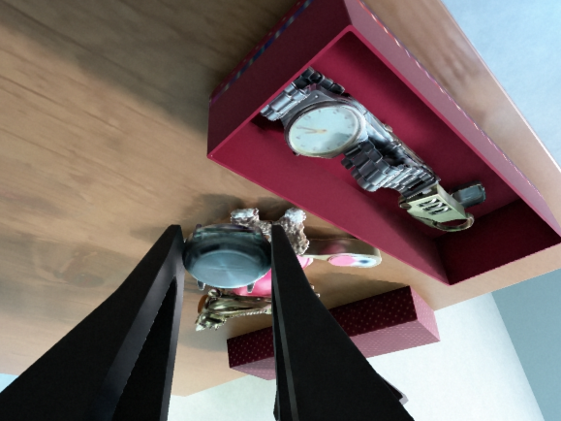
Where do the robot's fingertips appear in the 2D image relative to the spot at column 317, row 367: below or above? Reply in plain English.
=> The robot's fingertips appear above the spot at column 317, row 367 in the 2D image.
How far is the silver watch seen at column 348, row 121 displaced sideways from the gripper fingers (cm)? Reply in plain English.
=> 4.5 centimetres right.
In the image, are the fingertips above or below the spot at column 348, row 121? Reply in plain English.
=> In the image, the fingertips are below the spot at column 348, row 121.
